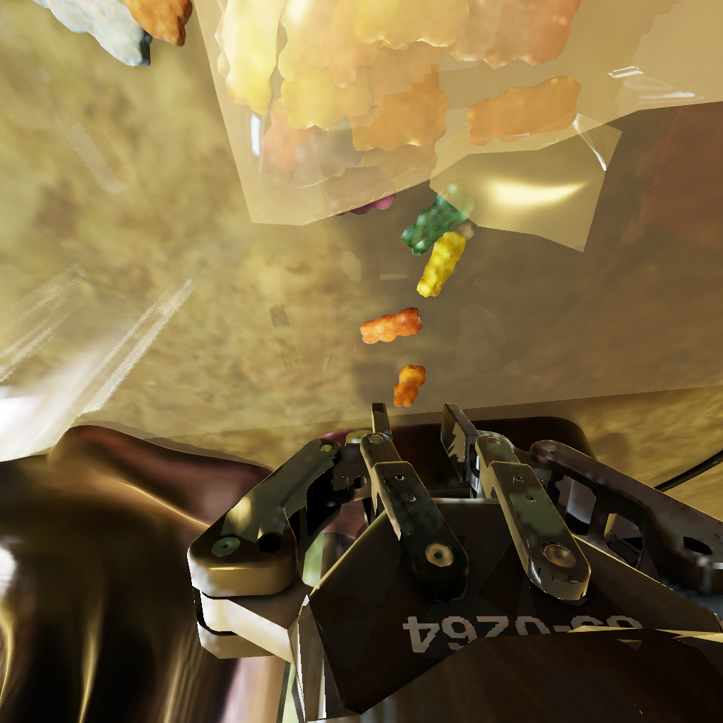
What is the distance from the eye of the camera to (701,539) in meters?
0.077

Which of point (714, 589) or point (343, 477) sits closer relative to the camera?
point (714, 589)

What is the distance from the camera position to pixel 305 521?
0.100m

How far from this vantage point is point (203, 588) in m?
0.070

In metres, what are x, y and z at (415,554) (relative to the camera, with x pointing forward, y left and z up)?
(0.067, -0.011, -0.040)

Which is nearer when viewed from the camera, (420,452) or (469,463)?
(469,463)

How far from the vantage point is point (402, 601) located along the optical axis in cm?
6.3

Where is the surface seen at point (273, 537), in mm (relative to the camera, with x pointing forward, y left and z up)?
(77, 21, -42)

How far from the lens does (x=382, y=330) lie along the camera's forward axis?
15.2 cm

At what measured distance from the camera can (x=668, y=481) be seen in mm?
262

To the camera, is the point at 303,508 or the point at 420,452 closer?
the point at 303,508

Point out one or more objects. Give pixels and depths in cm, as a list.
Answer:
- green gummy bear (435, 222): 12.0 cm
- black power cord (671, 485): 26.0 cm
- yellow gummy bear (440, 272): 13.0 cm
- yellow-orange gummy bear (411, 375): 17.1 cm
- orange gummy bear (379, 331): 15.2 cm

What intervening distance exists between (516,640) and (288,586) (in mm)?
54

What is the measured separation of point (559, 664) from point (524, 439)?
181mm

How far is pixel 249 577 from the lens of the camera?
6.9cm

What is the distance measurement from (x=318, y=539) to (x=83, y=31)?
24.8 cm

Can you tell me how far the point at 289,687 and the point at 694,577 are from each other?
178mm

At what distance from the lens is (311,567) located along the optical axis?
0.665 ft
